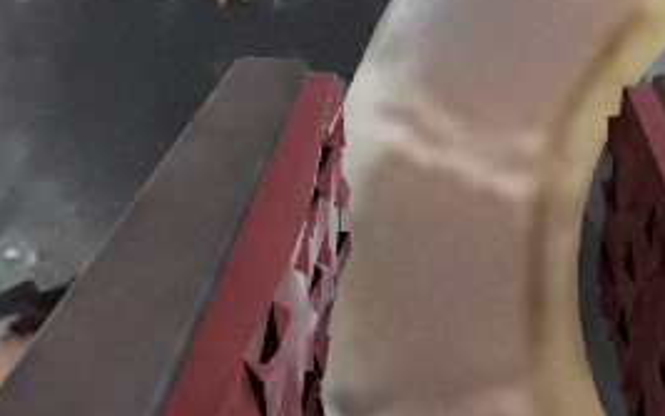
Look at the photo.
the point at x=569, y=36 range from camera: 0.076 metres
the point at x=469, y=235 depth estimate: 0.076 metres
the point at x=432, y=190 camera depth: 0.077 metres
the point at x=158, y=285 z-depth: 0.045 metres
depth of the point at x=534, y=327: 0.075 metres
distance from camera to the point at x=501, y=113: 0.077 metres
the point at x=439, y=90 camera range: 0.077 metres
